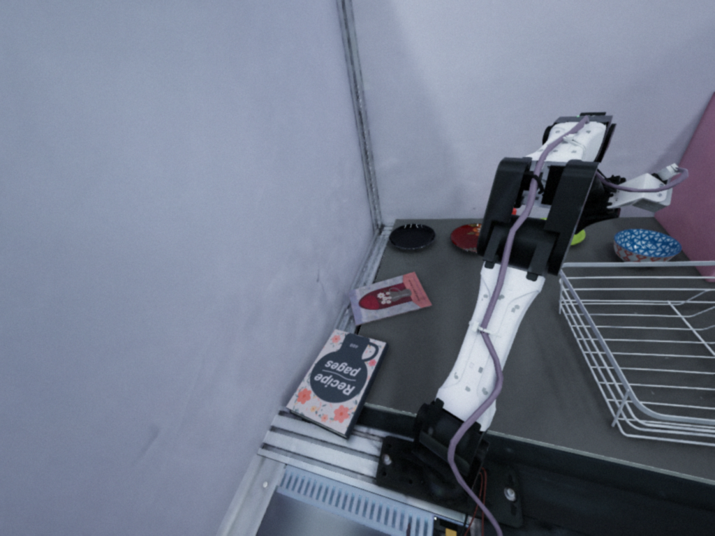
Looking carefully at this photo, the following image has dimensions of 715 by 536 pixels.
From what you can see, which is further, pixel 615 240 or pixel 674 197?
pixel 674 197

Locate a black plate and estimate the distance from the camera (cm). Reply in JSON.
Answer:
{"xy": [422, 234], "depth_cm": 93.3}

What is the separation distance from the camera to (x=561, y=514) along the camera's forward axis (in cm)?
37.2

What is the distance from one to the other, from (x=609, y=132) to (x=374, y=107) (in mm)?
613

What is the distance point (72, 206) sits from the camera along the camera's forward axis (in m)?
0.245

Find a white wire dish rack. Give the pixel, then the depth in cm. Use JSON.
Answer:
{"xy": [634, 400], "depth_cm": 36.1}

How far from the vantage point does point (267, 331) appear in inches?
20.03

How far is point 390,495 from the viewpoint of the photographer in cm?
42.0

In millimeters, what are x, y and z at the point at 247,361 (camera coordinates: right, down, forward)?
(-184, 157, 465)

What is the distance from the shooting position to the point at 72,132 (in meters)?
0.241

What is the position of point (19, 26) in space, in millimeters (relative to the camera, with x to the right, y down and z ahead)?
(-255, -182, 209)

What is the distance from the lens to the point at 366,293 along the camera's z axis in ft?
2.488

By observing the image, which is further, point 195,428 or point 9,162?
point 195,428

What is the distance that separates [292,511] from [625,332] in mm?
690

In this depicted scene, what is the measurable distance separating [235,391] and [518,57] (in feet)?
3.143

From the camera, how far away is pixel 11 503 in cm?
22.0

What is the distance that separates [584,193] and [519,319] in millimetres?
148

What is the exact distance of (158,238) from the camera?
316mm

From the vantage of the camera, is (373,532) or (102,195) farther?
(373,532)
